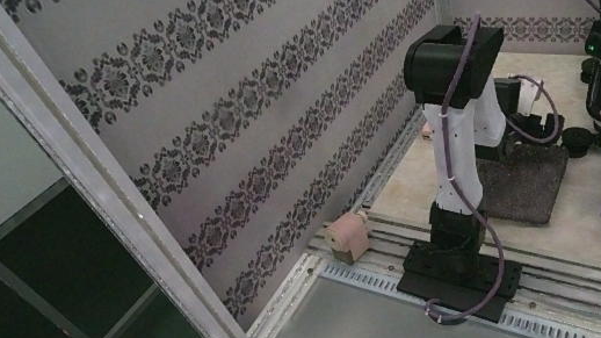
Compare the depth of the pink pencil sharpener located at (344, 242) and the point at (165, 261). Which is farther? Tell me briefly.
Looks like the pink pencil sharpener located at (344, 242).

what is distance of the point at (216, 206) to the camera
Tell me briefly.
It's 29.6 inches away.

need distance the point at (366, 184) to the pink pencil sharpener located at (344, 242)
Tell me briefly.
My estimate is 12.3 inches.

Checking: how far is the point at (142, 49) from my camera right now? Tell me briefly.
Around 24.4 inches.

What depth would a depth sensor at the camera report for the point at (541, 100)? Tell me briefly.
It's about 42.4 inches away.

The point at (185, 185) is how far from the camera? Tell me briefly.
Close to 27.6 inches.

